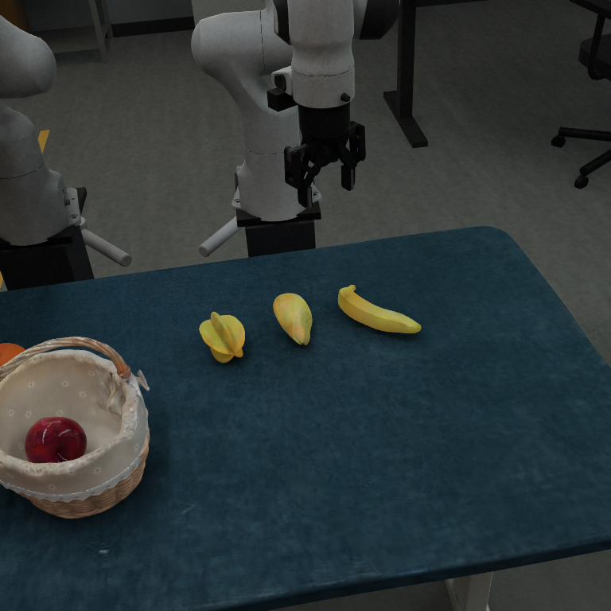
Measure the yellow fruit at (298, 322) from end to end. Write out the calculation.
Real size ≈ 8.6 cm
Opposite edges: (281, 294), (309, 339)
Size in pixels = √((309 - 281)² + (339 - 294)²) = 53 px
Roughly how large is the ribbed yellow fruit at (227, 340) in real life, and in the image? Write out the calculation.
Real size ≈ 8.5 cm
Opposite edges: (210, 313), (238, 357)
Size in pixels = √((238 - 210)² + (357 - 313)²) = 52 px
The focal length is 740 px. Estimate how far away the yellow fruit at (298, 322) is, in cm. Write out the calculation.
Depth = focal length × real size / size in pixels = 740 × 8.6 / 53 = 120.1 cm
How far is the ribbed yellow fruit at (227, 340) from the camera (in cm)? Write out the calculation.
Depth = focal length × real size / size in pixels = 740 × 8.5 / 52 = 121.0 cm
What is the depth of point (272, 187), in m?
1.459
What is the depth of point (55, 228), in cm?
148.7
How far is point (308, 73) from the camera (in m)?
1.008
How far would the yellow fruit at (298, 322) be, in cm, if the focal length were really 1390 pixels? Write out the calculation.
Depth = focal length × real size / size in pixels = 1390 × 8.6 / 53 = 225.5 cm
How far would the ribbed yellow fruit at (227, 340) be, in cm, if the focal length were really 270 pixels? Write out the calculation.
Depth = focal length × real size / size in pixels = 270 × 8.5 / 52 = 44.1 cm
